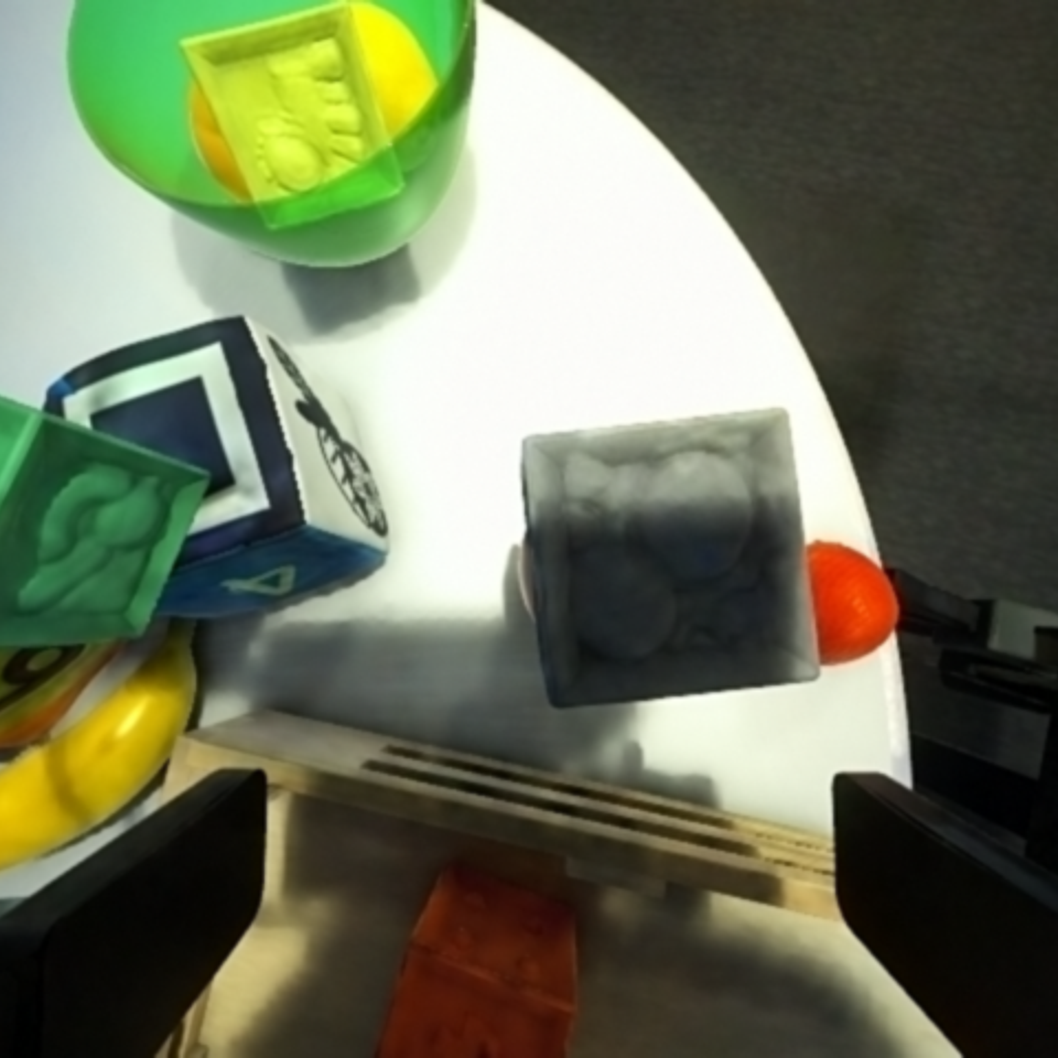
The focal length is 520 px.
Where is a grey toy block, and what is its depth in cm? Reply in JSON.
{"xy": [622, 541], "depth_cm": 10.5}
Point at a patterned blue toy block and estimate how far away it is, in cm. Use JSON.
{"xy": [289, 477], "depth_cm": 15.9}
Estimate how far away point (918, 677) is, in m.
1.18
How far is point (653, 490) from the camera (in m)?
0.10
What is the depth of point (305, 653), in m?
0.23
